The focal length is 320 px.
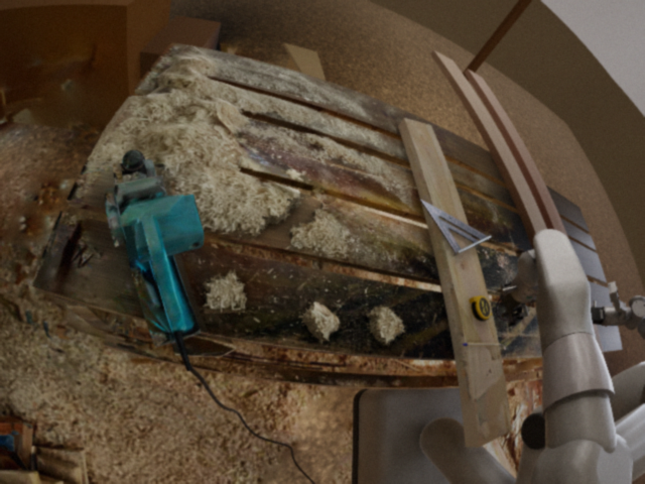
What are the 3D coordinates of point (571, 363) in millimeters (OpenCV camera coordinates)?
(273, 133, 251)

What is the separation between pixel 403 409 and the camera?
1077mm

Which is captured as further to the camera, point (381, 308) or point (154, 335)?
point (381, 308)

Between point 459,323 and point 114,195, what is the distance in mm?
789

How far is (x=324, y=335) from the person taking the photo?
58.7cm

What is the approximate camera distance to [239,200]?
0.658 m

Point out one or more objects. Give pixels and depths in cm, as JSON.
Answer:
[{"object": "pale wooden plank", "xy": [476, 410], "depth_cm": 58.4}, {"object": "grey metal speed square", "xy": [444, 228], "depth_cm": 80.2}, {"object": "teal electric planer", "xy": [140, 194], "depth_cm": 49.6}]

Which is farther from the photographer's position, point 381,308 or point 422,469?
point 422,469

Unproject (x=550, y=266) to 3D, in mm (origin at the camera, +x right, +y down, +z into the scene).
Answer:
(309, 33, 349)

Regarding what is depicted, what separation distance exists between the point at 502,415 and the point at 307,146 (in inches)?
34.10

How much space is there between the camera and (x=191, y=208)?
51.9 centimetres

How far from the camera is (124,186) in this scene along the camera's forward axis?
1.600 ft

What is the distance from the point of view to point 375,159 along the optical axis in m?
0.908

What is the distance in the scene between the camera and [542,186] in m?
1.269

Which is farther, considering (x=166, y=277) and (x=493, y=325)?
(x=493, y=325)

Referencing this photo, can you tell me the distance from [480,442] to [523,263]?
43.7 centimetres

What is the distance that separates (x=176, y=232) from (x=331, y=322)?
33.1cm

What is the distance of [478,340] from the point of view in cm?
67.8
